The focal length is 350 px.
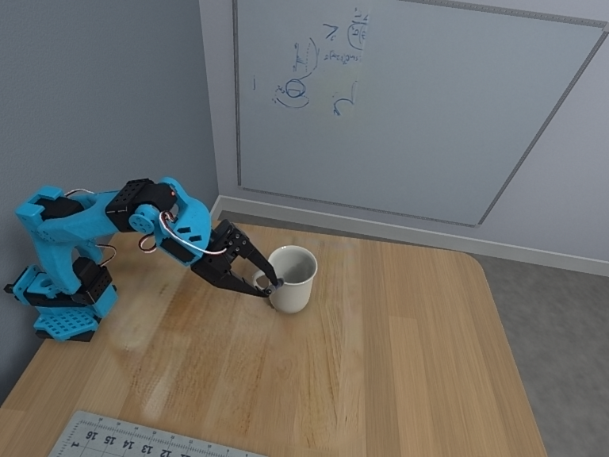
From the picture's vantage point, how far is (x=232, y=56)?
1.310 m

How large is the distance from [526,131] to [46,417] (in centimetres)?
160.4

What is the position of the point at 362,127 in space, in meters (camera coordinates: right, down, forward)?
(0.237, -0.412, 1.426)

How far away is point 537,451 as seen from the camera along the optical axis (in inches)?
19.58

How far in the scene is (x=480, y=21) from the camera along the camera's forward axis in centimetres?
111.5

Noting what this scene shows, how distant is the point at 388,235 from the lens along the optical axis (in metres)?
1.812

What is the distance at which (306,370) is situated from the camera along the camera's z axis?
54.7 centimetres

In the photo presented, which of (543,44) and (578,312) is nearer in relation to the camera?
(543,44)

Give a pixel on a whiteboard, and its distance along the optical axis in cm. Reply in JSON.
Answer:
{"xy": [324, 91], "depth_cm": 134.6}

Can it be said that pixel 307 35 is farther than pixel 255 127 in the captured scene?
No

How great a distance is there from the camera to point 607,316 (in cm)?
160.9

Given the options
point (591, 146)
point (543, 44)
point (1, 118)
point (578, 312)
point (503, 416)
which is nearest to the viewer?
point (503, 416)

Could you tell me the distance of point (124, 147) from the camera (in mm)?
912

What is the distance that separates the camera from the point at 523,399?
547mm

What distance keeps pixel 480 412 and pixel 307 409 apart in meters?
0.263

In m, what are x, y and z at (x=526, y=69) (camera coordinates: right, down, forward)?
(0.754, -0.541, 1.190)

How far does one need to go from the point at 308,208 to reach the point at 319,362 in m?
1.265

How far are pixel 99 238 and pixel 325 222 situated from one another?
1128 millimetres
